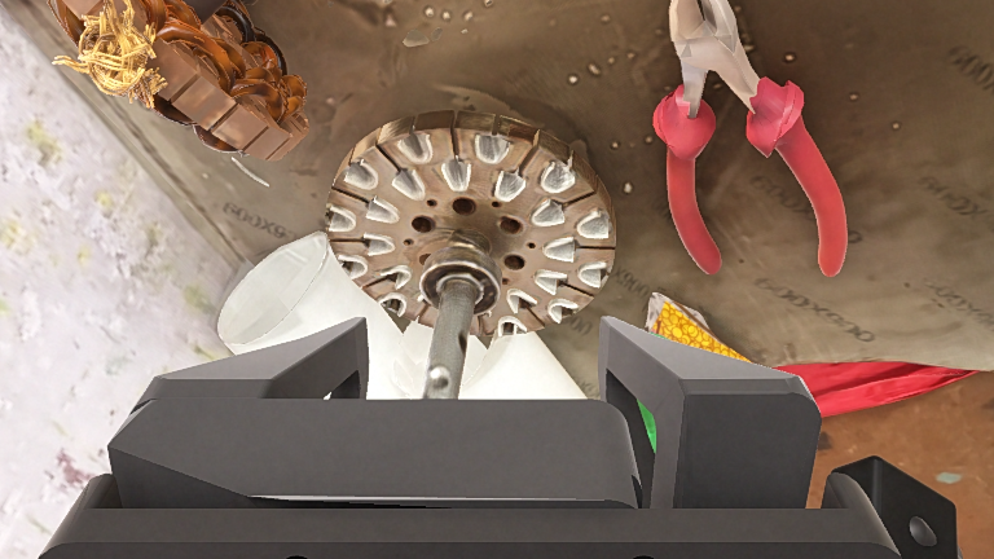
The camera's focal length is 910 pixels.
In the pointing direction, the distance still to close between the jaws and the red-handled cutting pliers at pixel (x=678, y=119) is 185 millimetres.
In this image, the red-handled cutting pliers sits on the gripper's right.
Getting the TCP in line with the frayed wire tuft takes 100 millimetres left and 48 millimetres up.
In the gripper's forward direction, the gap from the tips to the frayed wire tuft measures 75 millimetres.
